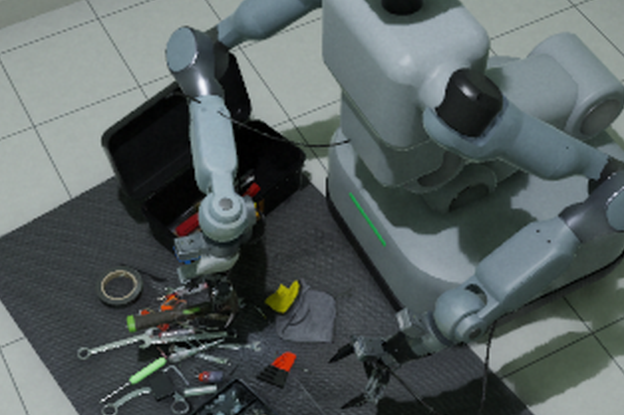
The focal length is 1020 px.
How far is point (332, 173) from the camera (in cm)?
232.2
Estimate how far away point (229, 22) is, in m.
2.011
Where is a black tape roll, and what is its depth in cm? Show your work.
Position in the image: (106, 278)
Opposite edges: (95, 287), (142, 287)
Size in the image = 142 - 95 = 47 px
Real size ≈ 11.0 cm
Depth = focal length × real size / size in the image = 1020 × 11.0 / 47 = 238.7 cm
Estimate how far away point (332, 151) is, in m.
2.318
